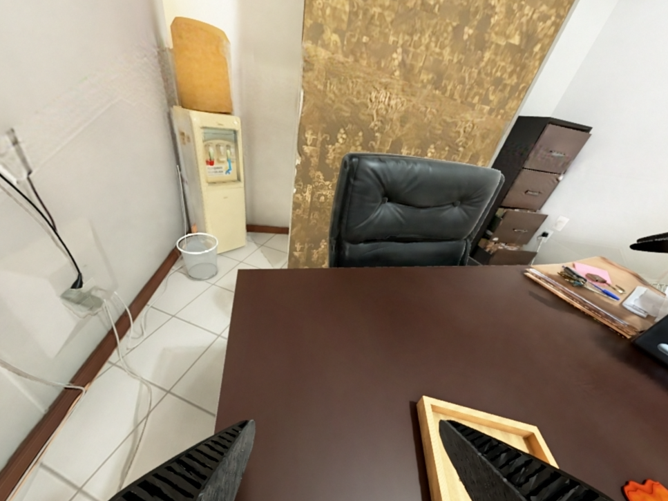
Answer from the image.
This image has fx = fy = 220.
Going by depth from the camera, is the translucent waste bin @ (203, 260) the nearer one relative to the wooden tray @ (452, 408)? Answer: no
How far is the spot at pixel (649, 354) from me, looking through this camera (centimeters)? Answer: 50.9
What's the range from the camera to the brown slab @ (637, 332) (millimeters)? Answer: 535
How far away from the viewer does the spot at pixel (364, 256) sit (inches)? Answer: 25.8
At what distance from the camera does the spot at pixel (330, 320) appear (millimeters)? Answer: 424
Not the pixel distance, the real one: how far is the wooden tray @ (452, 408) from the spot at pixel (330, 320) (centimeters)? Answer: 21.8
